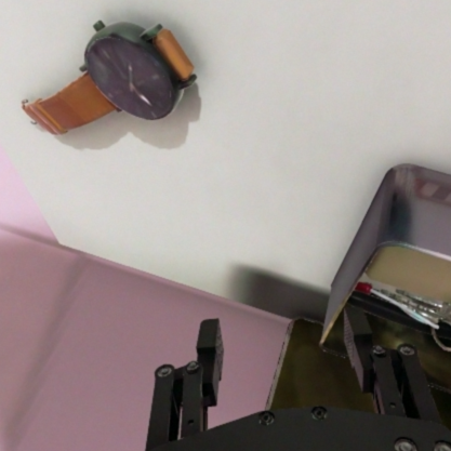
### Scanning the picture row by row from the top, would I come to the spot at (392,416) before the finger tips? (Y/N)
N

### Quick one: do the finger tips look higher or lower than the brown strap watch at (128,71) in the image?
lower

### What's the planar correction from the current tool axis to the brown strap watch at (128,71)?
6.3 centimetres left, 10.5 centimetres up

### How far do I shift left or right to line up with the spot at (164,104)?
5.0 centimetres left

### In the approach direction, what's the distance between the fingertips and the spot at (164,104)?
4.7 centimetres

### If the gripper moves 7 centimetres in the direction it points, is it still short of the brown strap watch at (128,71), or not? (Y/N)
N

